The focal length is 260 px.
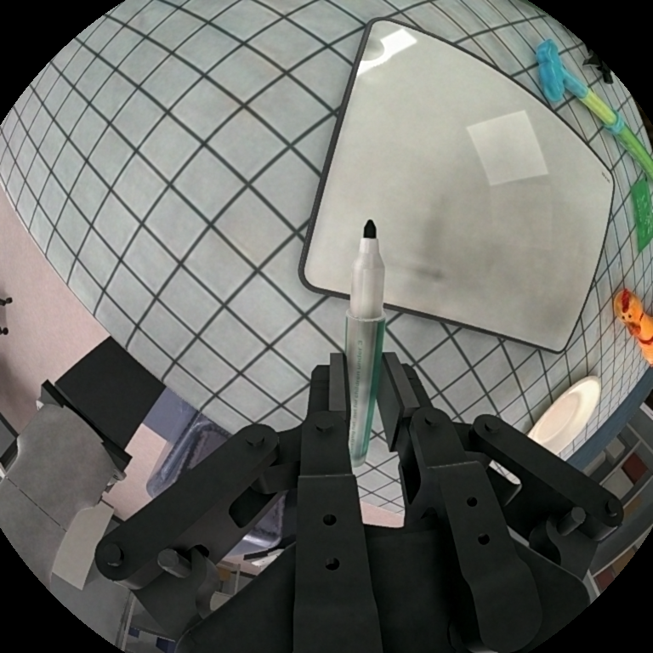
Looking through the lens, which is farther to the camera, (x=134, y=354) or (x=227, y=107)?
(x=134, y=354)

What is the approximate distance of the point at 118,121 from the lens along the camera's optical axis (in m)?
0.116

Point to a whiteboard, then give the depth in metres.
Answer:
[487, 255], 0.170 metres

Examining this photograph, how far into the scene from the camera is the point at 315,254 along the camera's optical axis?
0.167 metres

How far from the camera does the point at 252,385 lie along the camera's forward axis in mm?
216

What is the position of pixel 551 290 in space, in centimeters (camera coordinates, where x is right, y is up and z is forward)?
(21.0, 3.4, 18.2)

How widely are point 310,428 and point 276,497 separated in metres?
0.026

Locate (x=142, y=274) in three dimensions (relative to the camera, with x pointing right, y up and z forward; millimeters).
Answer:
(-146, 41, 172)

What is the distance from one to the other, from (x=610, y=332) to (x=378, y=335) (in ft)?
1.300

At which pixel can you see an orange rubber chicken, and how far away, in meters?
(624, 300), 0.167 meters

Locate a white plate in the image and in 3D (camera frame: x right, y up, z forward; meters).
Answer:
[567, 416], at (0.373, -0.139, 0.271)

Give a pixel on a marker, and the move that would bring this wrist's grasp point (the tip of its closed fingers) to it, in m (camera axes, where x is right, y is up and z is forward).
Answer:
(357, 319), offset (-0.004, 0.025, -0.014)

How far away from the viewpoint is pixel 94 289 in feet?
0.566

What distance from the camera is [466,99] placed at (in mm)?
120

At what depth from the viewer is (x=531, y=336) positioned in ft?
0.660

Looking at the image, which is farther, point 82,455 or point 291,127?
point 82,455

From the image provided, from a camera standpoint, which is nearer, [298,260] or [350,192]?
[350,192]

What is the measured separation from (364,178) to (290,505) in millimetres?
612

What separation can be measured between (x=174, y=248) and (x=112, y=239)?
6.5cm

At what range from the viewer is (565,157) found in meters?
0.130

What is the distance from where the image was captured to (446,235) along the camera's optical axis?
0.164 m
